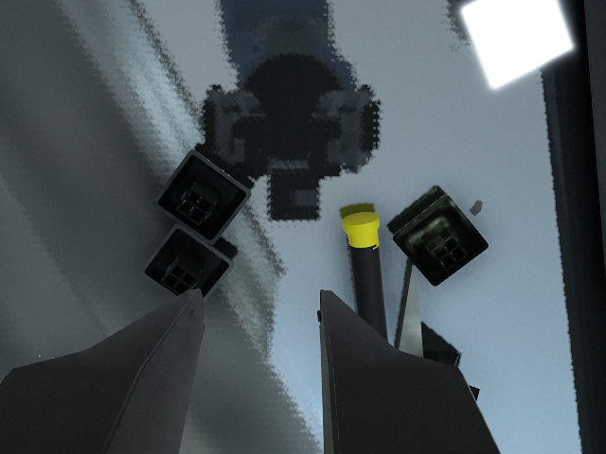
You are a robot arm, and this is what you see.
Operator: Where along the depth axis is the lone black keycap at (448, 238), counting from the camera? [inches]
Robot: 4.9 in.
Operator: Estimate depth: the yellow capped mini screwdriver at (363, 226). [inches]
Robot: 5.0 in.
Operator: Estimate the distance between the camera and the surface at (595, 2). [inches]
Robot: 4.3 in.
Operator: How far does the camera sit from the surface at (309, 277)? [inches]
Robot: 5.5 in.
Operator: Depth reading at the surface at (94, 31)? [inches]
Robot: 4.8 in.
Operator: From the camera, how far is the surface at (366, 108)? [inches]
Robot: 5.0 in.
Operator: Give me the depth of the surface at (78, 1). [inches]
Robot: 4.7 in.
